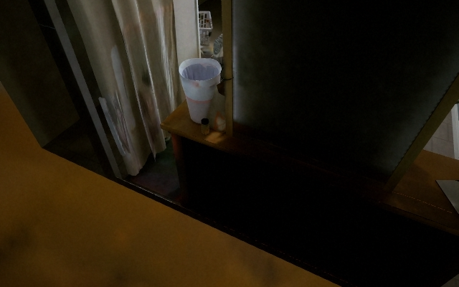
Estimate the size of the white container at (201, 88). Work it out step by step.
True span ≈ 20.9 cm
Edges: (181, 80), (220, 80)
Apparent span = 220 - 181 = 39 px
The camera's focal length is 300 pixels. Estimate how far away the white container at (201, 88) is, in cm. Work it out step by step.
Depth = focal length × true span / apparent span = 300 × 20.9 / 39 = 160.8 cm
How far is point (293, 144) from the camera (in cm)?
155.1
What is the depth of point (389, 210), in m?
1.426
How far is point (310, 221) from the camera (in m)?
1.777
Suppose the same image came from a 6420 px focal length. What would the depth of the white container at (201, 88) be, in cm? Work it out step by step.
Depth = focal length × true span / apparent span = 6420 × 20.9 / 39 = 3440.5 cm
